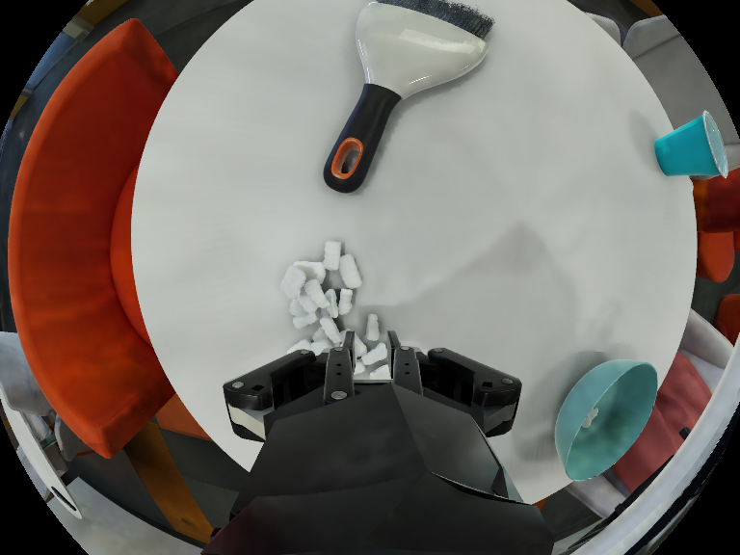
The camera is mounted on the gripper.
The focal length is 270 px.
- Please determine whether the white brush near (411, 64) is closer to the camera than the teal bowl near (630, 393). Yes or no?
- yes
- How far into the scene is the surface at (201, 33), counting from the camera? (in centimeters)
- 87.0 cm
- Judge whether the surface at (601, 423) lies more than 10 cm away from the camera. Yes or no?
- yes
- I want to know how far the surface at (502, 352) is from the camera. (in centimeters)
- 25.4 cm
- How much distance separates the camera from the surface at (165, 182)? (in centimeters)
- 24.0 cm
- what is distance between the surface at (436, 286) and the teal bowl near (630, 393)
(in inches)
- 13.6 in
